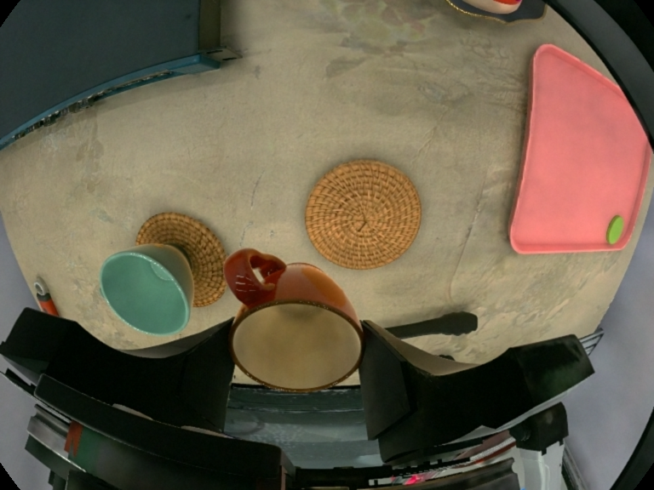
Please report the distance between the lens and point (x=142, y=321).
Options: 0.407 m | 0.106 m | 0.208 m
0.208 m
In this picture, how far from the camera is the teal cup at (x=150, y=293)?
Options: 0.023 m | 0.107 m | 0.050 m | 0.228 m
0.228 m
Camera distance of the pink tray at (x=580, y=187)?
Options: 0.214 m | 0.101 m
0.214 m
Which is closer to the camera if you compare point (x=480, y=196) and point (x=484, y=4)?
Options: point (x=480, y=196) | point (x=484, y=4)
point (x=484, y=4)
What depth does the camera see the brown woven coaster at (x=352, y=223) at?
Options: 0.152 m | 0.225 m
0.225 m
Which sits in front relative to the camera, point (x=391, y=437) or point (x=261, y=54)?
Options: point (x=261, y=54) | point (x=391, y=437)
point (x=391, y=437)
